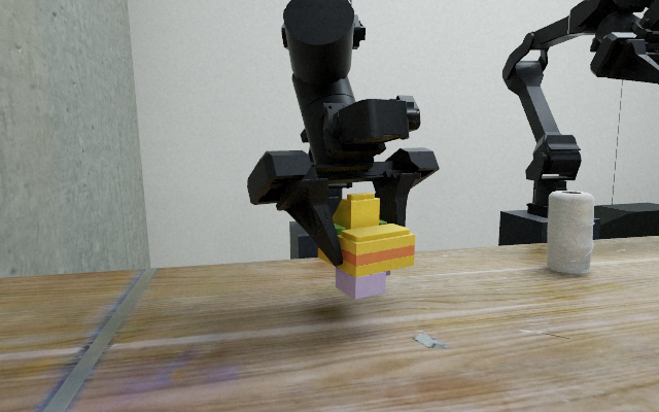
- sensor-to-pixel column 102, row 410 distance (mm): 255
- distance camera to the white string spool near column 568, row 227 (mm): 495
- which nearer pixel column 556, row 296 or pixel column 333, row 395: pixel column 333, row 395
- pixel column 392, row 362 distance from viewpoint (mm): 307
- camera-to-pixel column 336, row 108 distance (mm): 373
